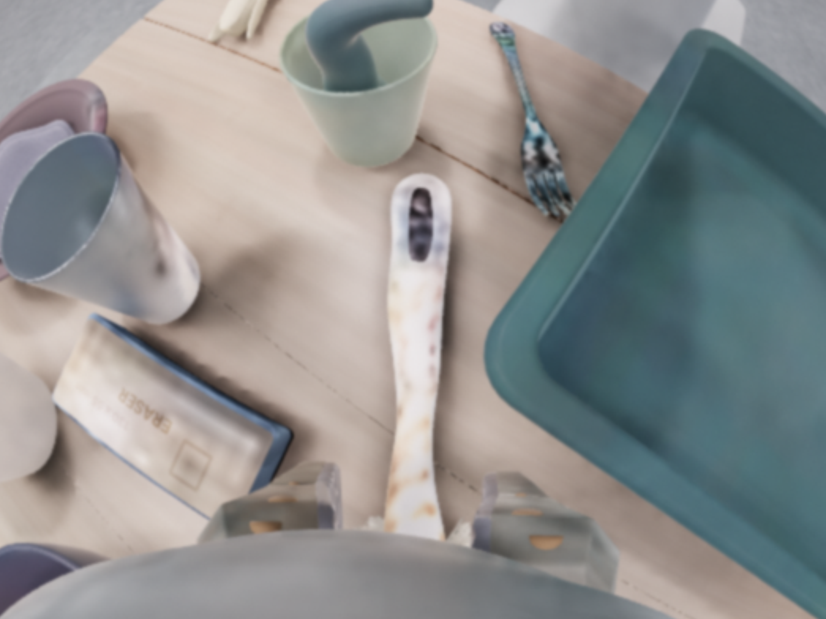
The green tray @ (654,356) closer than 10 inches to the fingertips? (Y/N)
Y.
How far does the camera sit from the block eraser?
~8 inches.
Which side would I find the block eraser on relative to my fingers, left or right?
Left.
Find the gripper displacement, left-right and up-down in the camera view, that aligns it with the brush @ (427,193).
0 inches right / 6 inches up.
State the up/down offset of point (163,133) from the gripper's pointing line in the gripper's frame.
8 inches up.
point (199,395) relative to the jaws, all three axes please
4 inches left / 1 inch up / 1 inch forward.
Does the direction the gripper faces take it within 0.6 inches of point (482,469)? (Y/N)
N.
